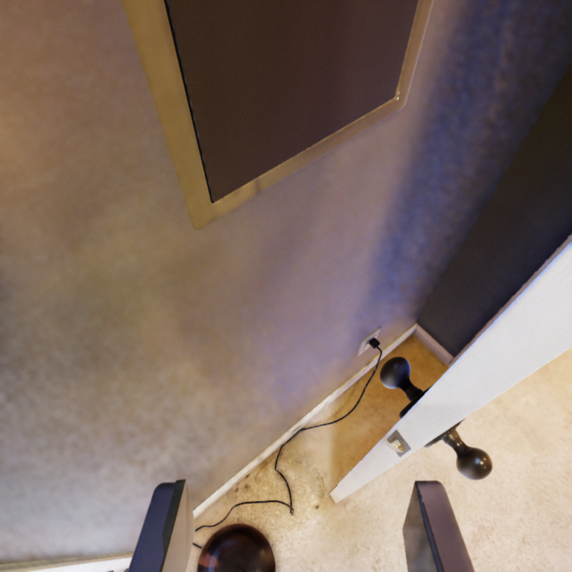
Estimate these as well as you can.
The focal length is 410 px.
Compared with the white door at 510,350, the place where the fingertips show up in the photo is lower.
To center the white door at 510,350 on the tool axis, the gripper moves 130 mm right and 59 mm down.
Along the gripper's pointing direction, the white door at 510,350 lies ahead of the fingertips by 131 mm.
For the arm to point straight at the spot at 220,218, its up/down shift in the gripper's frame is 30 mm down.
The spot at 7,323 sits 271 mm from the gripper's fingertips.
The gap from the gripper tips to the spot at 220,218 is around 286 mm.
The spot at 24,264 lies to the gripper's left.
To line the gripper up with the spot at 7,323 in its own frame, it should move 196 mm left and 69 mm down.
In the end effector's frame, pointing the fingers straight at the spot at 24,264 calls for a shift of 169 mm left and 23 mm down.
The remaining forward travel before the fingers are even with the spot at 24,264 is 172 mm.
